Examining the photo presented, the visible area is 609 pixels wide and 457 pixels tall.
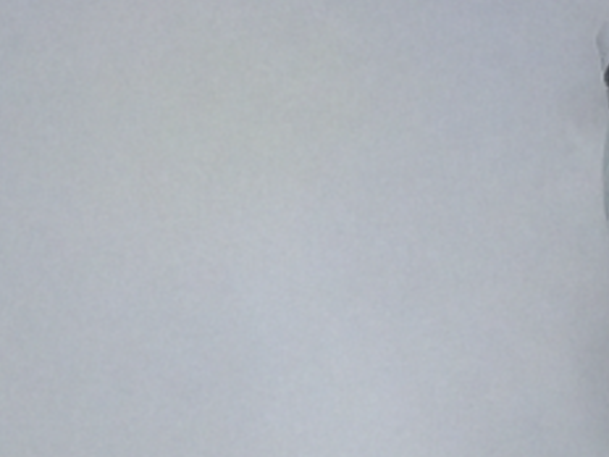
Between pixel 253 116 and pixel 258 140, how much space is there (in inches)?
0.46

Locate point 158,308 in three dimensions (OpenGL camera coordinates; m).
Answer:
(-0.054, -0.030, -0.487)

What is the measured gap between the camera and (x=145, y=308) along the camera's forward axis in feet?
1.602

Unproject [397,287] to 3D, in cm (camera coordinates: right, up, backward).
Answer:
(3.4, -2.2, -46.9)

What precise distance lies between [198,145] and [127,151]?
0.030 metres

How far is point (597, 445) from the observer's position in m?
0.426

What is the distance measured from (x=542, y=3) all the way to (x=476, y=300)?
0.132 meters

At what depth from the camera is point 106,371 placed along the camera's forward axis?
1.575 ft

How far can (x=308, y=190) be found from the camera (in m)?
0.496

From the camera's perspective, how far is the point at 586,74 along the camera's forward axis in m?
0.492

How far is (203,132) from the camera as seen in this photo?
51.9cm

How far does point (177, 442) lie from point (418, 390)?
0.288ft

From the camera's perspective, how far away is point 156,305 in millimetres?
488

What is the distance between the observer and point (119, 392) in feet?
1.558

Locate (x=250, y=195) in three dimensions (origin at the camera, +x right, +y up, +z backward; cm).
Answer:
(-2.1, 1.3, -50.1)

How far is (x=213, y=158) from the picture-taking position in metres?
0.512
